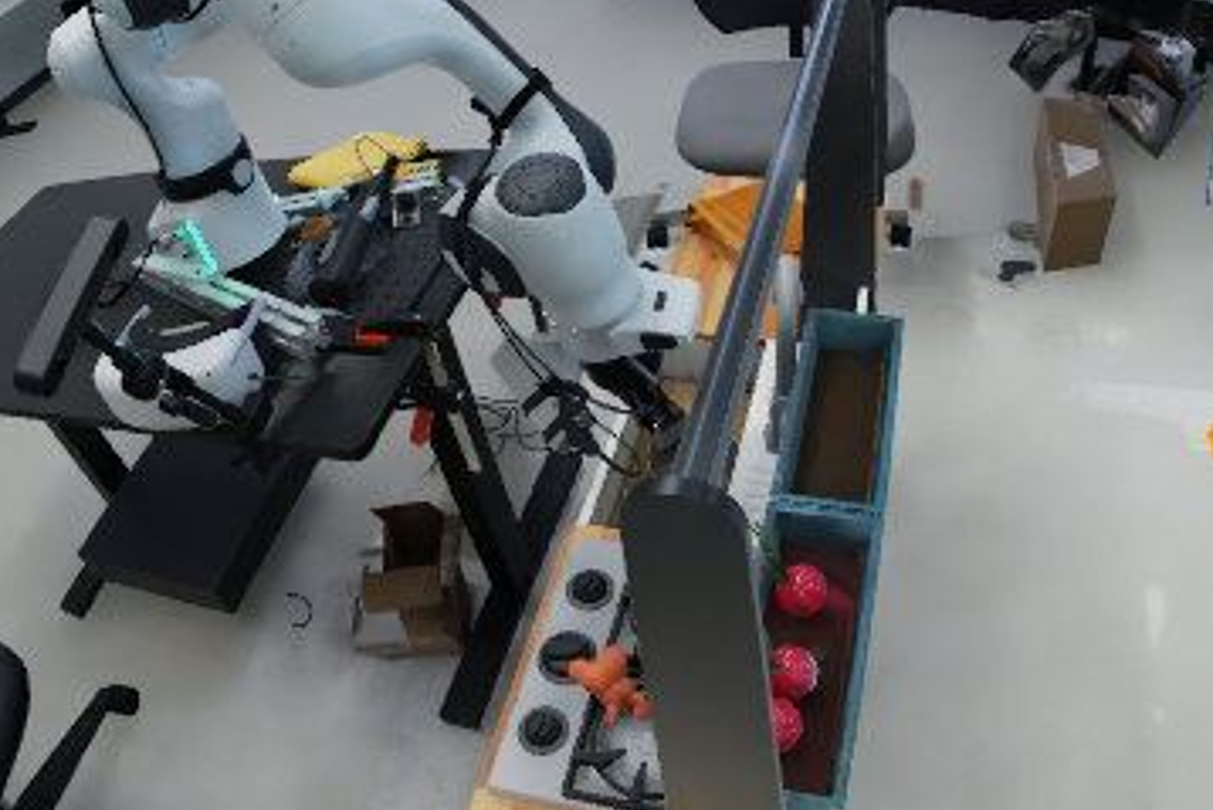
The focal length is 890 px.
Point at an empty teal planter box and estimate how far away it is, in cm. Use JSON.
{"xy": [855, 337], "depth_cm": 91.4}
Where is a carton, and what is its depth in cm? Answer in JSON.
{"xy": [445, 618], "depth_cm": 149.1}
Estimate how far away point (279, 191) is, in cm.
123.4
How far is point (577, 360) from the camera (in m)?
0.767
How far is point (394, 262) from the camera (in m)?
1.043
